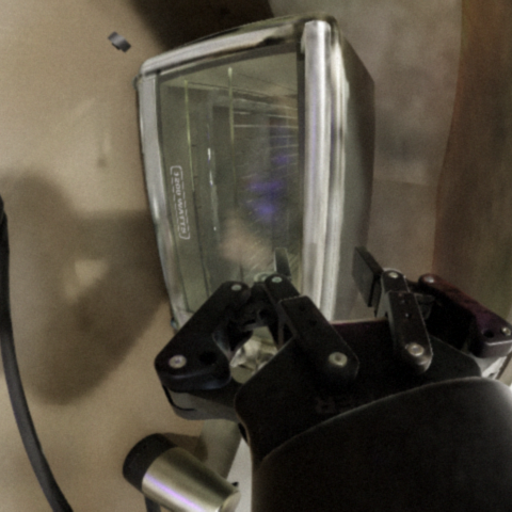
[request] Going 3.3in along the direction the fingers point: short of the spot at pixel (486, 243) still? (Y/N)
[reply] N
[request] distance gripper fingertips→the spot at pixel (95, 161) (inches)?
[reply] 11.6in
[request] Lateral shift needed to align the end effector with the spot at pixel (486, 243) (inches)?
[reply] right 7.5in
[request] What forward distance along the gripper's pointing direction separates the fingertips from the spot at pixel (466, 219) (inches)?
[reply] 5.9in
[request] You're trying to reach the spot at pixel (466, 219). Move left or right?
[reply] right
